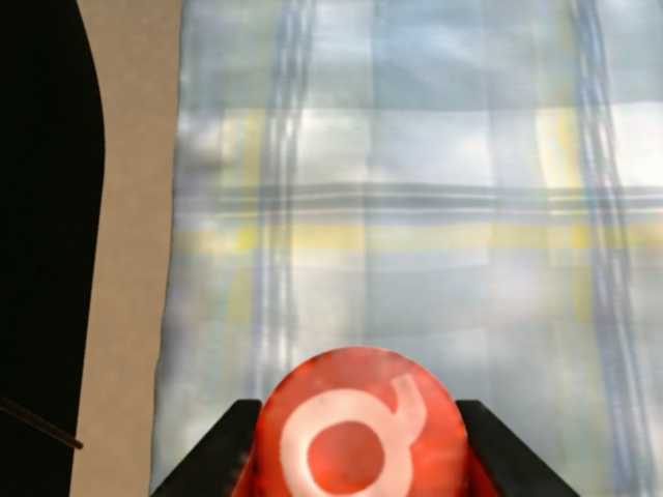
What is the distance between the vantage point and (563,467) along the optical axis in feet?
0.594

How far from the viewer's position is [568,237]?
203mm

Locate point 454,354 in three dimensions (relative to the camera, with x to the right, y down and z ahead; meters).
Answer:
(0.032, 0.028, 0.192)

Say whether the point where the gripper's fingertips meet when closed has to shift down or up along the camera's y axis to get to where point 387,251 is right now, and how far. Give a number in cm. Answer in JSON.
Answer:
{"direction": "up", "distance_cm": 2.8}

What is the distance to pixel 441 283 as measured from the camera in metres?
0.199

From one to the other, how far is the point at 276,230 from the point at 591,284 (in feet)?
0.284

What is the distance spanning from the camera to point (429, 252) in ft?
0.662

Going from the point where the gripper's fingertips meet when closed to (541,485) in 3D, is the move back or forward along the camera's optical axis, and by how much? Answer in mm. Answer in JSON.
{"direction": "back", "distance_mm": 27}

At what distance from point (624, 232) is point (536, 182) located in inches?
1.08

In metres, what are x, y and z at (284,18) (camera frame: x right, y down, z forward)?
(-0.015, -0.072, 0.232)

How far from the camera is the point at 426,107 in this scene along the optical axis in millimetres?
220

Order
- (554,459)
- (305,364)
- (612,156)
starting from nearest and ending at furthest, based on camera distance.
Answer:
(305,364) < (554,459) < (612,156)

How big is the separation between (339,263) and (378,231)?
14 mm

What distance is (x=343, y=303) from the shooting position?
0.645 ft

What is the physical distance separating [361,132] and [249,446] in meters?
0.132

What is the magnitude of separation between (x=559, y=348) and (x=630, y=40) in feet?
0.339

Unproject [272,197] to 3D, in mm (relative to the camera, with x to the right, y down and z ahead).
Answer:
(-16, -14, 207)

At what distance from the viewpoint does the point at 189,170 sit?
212 mm

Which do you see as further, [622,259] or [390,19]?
[390,19]

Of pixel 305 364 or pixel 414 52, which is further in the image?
pixel 414 52

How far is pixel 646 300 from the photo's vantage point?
0.197m

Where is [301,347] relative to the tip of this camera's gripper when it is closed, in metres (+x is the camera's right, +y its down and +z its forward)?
(-0.010, -0.003, 0.073)

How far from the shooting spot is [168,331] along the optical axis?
19.4 centimetres

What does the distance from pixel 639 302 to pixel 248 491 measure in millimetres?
136

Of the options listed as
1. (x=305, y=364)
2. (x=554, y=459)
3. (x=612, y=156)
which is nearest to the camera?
(x=305, y=364)

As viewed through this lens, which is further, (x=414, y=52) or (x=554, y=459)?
(x=414, y=52)

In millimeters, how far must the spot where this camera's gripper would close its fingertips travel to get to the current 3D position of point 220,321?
82
